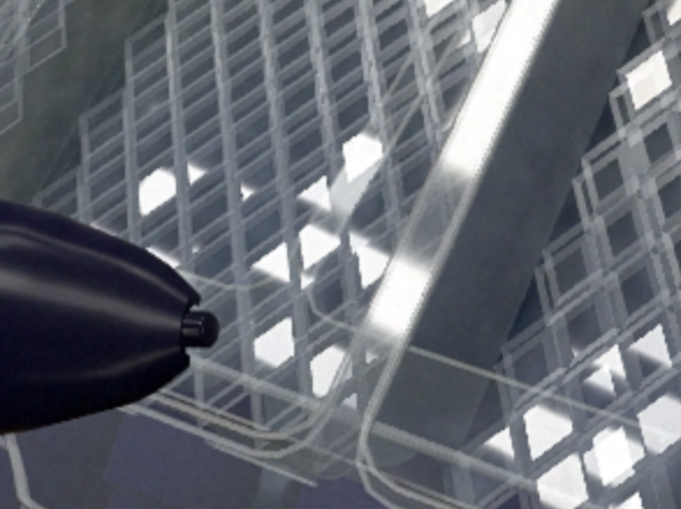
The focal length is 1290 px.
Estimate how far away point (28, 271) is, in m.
0.17
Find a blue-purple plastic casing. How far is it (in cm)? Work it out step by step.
Position in the image: (84, 334)
Opposite edges: (32, 204), (32, 430)
Span in pixels = 430 - 204 = 226 px
Actual span ≈ 3.0 cm
Distance from the camera = focal length × actual span / span in pixels = 1290 × 3.0 / 226 = 17.1 cm
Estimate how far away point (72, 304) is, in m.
0.16
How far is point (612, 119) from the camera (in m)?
0.25
